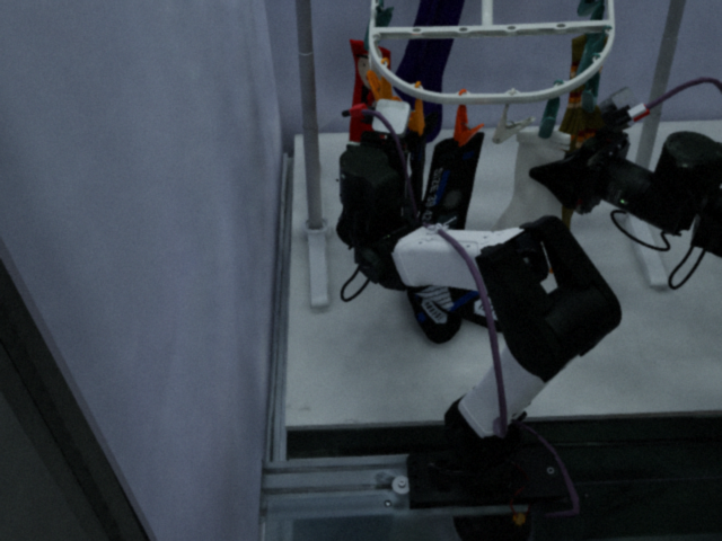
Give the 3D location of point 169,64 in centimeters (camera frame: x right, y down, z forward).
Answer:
(-16.1, -17.3, 65.1)

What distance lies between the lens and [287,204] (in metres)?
1.493

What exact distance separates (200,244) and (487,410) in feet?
1.222

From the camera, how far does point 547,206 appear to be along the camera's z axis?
3.493ft

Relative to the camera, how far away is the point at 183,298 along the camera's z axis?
0.654m

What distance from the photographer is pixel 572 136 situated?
3.795 feet

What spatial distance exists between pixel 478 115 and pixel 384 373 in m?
0.669

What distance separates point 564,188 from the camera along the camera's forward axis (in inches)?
39.24

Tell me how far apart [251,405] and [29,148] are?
0.651 metres

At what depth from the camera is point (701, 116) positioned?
1598 millimetres

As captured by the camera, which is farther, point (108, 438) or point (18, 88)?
point (108, 438)

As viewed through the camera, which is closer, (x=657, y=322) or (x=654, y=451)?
(x=654, y=451)

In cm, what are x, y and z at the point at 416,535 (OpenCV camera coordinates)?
(7.0, 33.4, 97.1)

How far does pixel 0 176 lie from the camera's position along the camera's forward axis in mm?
337

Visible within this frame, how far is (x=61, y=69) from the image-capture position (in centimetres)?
41.3

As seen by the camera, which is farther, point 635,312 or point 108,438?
point 635,312

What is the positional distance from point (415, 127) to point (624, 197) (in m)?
0.281
